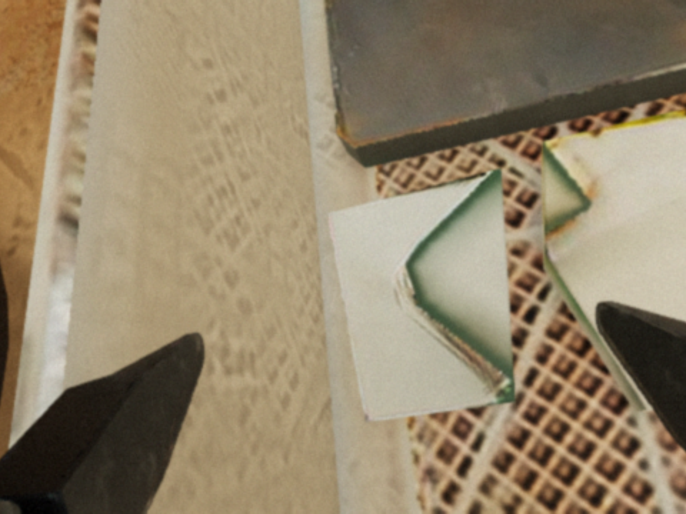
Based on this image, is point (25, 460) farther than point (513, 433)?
No

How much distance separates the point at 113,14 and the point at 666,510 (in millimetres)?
284

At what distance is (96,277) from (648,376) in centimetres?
13.5

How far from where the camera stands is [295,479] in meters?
0.223

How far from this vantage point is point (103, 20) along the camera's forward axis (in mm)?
173

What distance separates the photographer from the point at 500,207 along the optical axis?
279mm

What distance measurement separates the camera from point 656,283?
224 mm

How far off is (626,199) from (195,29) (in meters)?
0.206

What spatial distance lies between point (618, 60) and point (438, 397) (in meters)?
0.194

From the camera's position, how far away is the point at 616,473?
0.743 feet

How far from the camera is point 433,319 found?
0.271 m

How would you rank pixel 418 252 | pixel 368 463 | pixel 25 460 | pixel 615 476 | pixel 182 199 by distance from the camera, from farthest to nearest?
pixel 418 252
pixel 368 463
pixel 615 476
pixel 182 199
pixel 25 460

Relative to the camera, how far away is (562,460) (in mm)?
235

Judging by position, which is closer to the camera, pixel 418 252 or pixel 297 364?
pixel 297 364

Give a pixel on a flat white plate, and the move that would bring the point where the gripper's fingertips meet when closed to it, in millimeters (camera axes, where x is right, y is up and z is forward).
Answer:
[418, 333], offset (25, -25, 135)

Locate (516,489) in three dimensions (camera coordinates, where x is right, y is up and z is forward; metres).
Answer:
(0.079, -0.105, 0.237)

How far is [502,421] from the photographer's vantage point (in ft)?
0.813

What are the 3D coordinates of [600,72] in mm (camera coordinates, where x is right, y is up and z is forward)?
(132, 95, 265)
